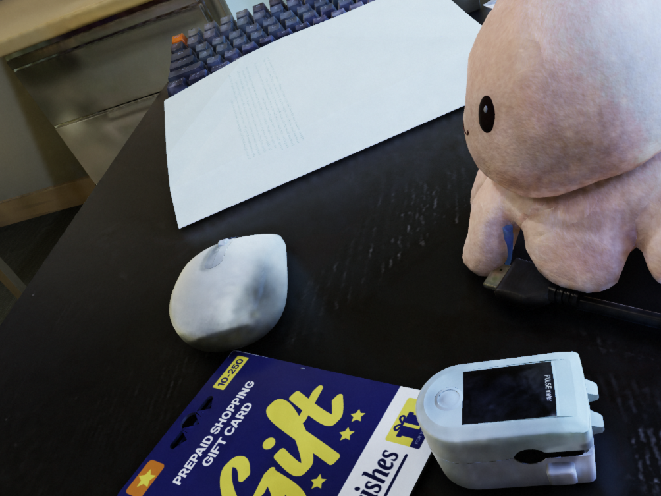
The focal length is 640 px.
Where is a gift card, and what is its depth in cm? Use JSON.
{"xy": [268, 449], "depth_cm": 28.3}
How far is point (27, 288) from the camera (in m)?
0.486
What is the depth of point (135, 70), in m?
1.430
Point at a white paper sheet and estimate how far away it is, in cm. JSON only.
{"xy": [247, 127], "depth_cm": 52.3}
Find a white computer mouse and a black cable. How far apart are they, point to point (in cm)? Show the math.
White computer mouse: at (243, 282), depth ~ 33.9 cm
Black cable: at (511, 279), depth ~ 30.1 cm
Offset in the image plane ~ 13.3 cm
Depth offset = 33.9 - 30.1 = 3.8 cm
Total distance = sqrt(offset in the image plane**2 + depth offset**2) = sqrt(13.3**2 + 3.8**2) = 13.8 cm
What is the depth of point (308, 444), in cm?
27.8
